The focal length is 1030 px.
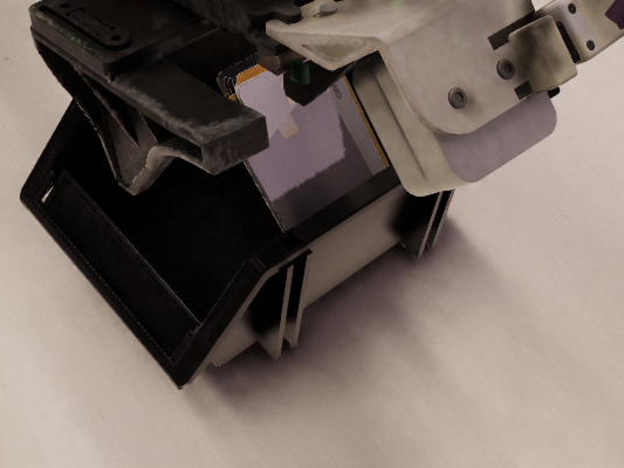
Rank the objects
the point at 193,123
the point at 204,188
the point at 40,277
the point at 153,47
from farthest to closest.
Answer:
the point at 204,188 → the point at 40,277 → the point at 153,47 → the point at 193,123

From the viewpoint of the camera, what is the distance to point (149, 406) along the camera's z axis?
0.44 meters

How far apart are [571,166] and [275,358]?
0.20m

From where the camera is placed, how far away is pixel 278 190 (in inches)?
18.50

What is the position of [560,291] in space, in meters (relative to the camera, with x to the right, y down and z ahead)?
(0.119, 0.028, 0.492)

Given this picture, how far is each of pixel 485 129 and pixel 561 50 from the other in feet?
0.10

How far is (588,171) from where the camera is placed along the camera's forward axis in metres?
0.54

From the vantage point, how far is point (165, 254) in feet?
1.57

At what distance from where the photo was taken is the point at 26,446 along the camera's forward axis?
42.1cm

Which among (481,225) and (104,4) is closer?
(104,4)

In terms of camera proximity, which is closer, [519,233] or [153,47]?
[153,47]

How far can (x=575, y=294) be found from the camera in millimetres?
492

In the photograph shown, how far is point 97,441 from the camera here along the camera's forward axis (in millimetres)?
425

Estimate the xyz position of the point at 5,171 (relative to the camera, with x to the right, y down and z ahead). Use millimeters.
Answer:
(-149, -31, 500)

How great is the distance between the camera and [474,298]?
485mm

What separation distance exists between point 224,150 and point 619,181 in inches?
12.14

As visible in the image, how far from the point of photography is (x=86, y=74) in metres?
0.34

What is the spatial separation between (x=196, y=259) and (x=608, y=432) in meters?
0.20

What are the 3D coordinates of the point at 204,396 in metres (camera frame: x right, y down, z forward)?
(-0.046, 0.070, 0.442)

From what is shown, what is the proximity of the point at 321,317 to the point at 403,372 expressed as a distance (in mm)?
45

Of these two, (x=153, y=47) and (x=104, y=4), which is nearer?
(x=153, y=47)

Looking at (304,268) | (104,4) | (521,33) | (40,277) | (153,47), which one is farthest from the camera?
(40,277)

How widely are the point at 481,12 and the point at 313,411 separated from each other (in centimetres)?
22.2
